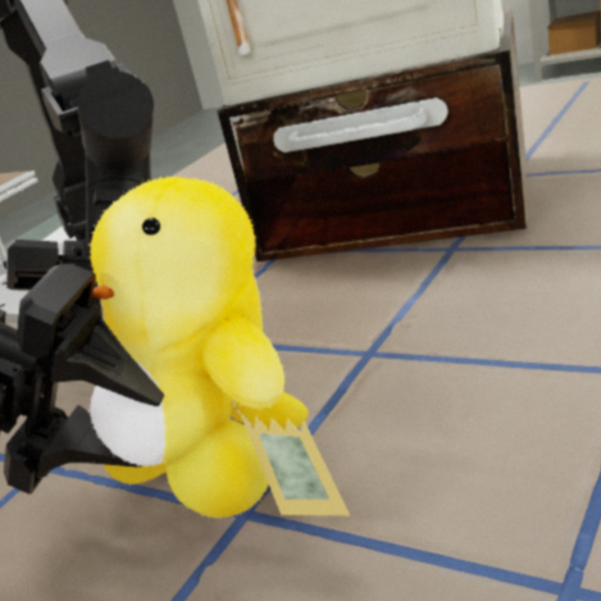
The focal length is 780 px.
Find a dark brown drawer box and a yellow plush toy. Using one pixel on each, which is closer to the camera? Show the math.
Dark brown drawer box: pixel (309, 194), depth ≈ 99.5 cm
Yellow plush toy: pixel (201, 286), depth ≈ 53.5 cm
Depths: 53.5 < 99.5
Closer to the camera: yellow plush toy
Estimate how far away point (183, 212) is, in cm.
52.8
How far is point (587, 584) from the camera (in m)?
0.47
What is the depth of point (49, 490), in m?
0.71
